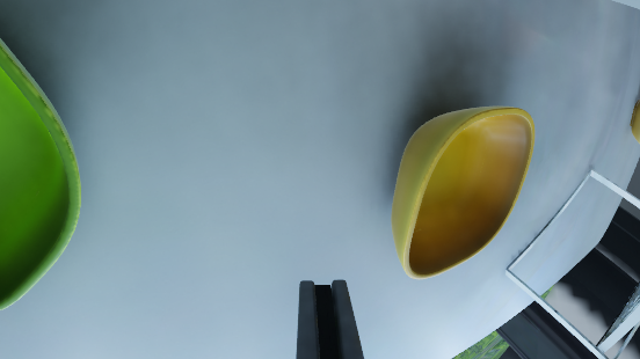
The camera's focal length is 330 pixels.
The yellow bowl at (x=478, y=192): still ahead of the fingertips after they advance 4 cm in the direction they face? Answer yes or no.
=> yes
The point at (x=531, y=1): still ahead of the fingertips after they advance 20 cm in the direction they face? Answer yes or no.
=> no
The point at (x=412, y=48): still ahead of the fingertips after they advance 4 cm in the direction they face? Answer yes or no.
=> yes
The point at (x=285, y=265): still ahead of the fingertips after they advance 4 cm in the direction they face? Answer yes or no.
=> yes
Sideways move to line up with the point at (x=412, y=48), please.
=> 4.5 cm right
Sideways and up-down adjustment to point the claw at the point at (x=531, y=1)?
=> 14.2 cm right, then 10.8 cm up
